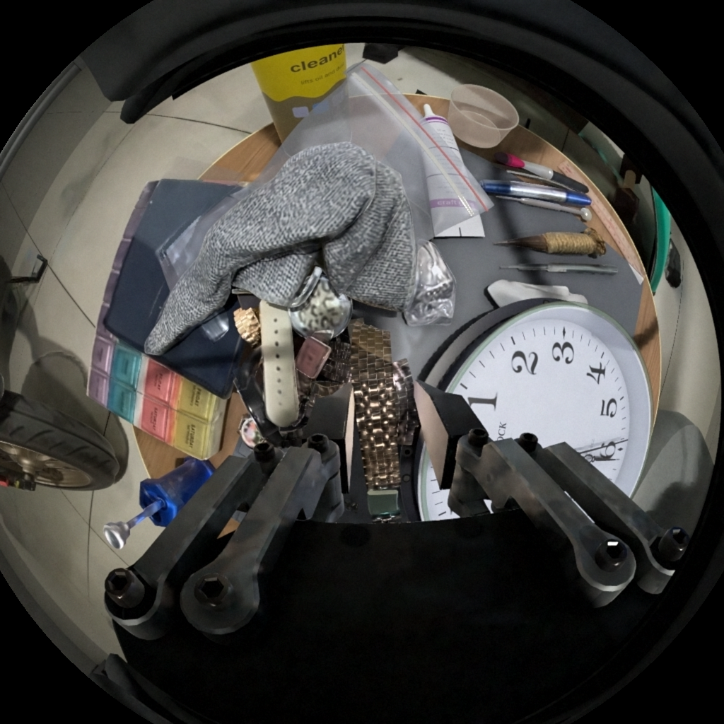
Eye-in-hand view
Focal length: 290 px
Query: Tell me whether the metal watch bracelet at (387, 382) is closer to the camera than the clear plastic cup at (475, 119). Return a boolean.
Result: true
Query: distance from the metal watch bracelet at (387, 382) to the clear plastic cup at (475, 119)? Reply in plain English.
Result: My estimate is 293 millimeters.
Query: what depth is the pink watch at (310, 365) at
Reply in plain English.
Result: Somewhere near 173 millimeters.
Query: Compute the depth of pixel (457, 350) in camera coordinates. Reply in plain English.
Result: About 182 millimeters from the camera.
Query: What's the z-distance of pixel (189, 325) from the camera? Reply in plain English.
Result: It's roughly 163 millimeters from the lens.
